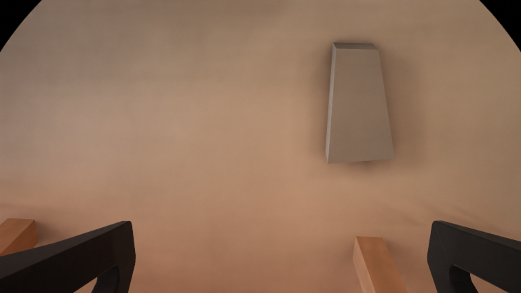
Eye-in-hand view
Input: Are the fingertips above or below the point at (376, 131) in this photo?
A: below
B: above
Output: A: below
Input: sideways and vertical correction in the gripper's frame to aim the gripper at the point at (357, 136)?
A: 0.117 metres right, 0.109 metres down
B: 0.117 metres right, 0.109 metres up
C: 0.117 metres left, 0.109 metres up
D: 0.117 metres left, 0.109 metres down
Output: A: 0.117 metres right, 0.109 metres down
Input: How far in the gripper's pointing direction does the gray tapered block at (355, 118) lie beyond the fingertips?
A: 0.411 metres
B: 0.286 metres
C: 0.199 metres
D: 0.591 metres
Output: A: 0.411 metres
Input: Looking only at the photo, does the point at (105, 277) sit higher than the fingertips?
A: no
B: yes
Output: A: no
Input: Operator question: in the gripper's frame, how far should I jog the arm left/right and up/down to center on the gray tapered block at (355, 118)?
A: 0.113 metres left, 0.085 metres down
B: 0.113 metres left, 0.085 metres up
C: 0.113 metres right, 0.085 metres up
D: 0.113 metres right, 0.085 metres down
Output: D: 0.113 metres right, 0.085 metres down
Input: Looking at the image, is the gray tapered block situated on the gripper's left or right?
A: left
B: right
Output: B: right
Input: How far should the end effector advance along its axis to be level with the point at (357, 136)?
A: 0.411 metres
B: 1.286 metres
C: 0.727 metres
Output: A: 0.411 metres
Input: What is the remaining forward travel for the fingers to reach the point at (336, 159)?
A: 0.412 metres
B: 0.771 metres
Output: A: 0.412 metres
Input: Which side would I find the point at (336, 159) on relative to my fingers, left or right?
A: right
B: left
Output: A: right
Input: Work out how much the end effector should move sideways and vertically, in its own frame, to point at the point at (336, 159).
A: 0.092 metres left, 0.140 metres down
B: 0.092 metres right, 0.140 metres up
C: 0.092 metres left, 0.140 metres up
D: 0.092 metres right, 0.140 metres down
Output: D: 0.092 metres right, 0.140 metres down
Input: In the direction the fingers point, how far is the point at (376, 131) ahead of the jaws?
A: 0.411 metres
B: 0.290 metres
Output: A: 0.411 metres
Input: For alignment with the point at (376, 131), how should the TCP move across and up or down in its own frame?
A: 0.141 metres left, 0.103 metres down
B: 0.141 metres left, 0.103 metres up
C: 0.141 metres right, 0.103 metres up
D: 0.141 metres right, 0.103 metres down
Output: D: 0.141 metres right, 0.103 metres down
